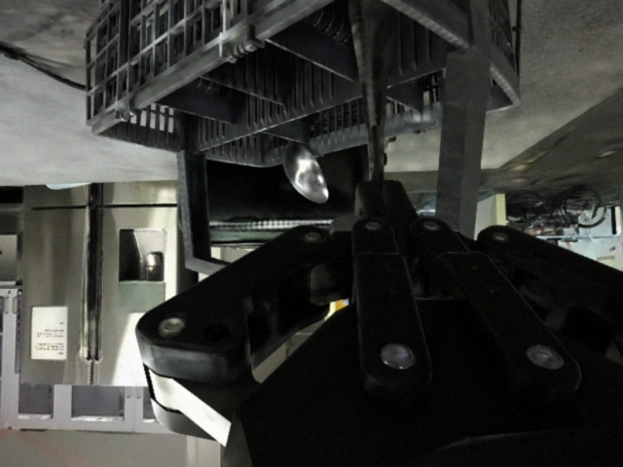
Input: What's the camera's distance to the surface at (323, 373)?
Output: 3.1 inches
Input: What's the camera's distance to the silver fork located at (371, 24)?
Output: 7.0 inches
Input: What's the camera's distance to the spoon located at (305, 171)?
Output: 13.2 inches
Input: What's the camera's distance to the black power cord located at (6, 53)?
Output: 15.6 inches
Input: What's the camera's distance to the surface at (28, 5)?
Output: 13.1 inches
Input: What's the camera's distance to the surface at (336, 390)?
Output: 2.9 inches
